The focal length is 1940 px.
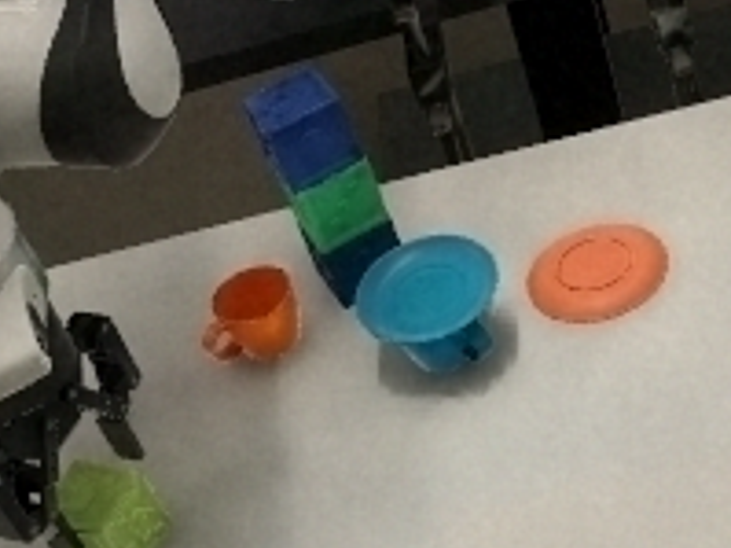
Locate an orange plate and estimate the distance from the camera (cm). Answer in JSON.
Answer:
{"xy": [611, 288], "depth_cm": 128.4}

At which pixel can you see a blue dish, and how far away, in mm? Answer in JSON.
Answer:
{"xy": [438, 270], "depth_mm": 1291}

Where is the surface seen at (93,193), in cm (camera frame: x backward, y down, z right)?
(-274.9, -11.5, -38.6)

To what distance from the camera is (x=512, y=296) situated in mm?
1322

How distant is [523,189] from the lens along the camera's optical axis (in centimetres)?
140.4

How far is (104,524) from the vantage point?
3.919 ft

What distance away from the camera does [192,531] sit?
124.6 cm

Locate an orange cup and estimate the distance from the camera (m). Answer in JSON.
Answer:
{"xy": [262, 314], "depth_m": 1.376}

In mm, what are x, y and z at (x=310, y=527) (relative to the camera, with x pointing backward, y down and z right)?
(-1217, 159, -35)

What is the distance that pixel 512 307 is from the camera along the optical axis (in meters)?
1.313

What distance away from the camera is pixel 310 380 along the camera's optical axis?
4.328ft

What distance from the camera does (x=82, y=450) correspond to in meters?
1.336

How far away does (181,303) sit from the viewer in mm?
1424
